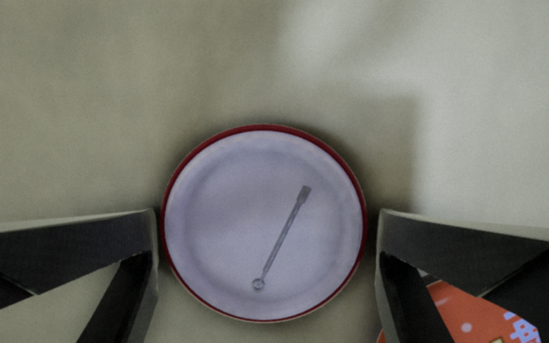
the round brooch at 252,216 distance from viewpoint: 9.3 centimetres
depth of point 114,195: 9.8 centimetres
range the round brooch at 252,216 to point 324,217: 1.7 centimetres
distance from camera to point 105,325: 7.8 centimetres
point 324,217 distance to camera: 9.3 centimetres
greater camera distance (point 161,341, point 390,229): Point 161,341
lens-to-point 116,3 distance: 8.9 centimetres
